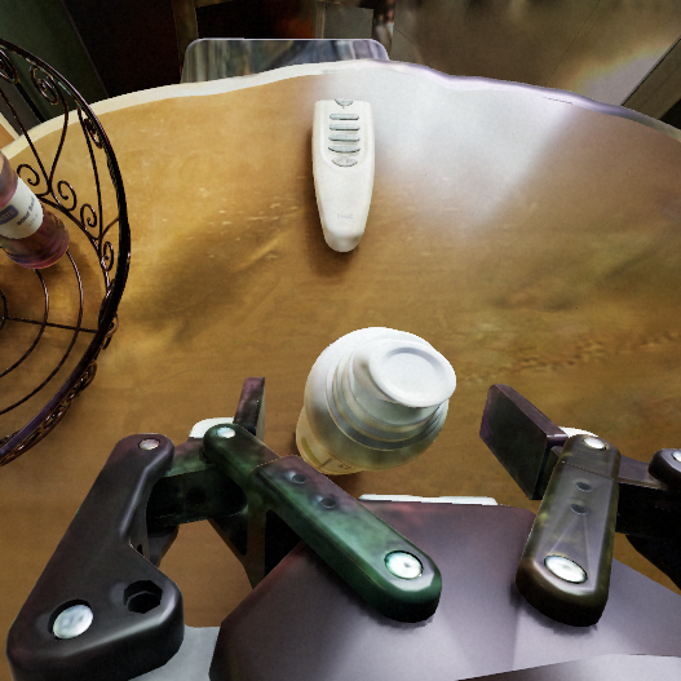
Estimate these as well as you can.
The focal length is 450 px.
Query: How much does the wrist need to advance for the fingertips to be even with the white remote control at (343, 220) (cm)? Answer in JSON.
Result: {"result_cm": 19.6}
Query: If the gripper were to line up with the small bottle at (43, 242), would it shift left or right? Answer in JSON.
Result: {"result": "left"}
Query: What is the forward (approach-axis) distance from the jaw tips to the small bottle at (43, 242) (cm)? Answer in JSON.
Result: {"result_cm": 16.6}
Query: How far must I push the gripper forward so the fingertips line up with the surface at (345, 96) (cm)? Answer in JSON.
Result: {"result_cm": 29.9}
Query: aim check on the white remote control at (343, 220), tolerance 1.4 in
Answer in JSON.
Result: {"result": false}
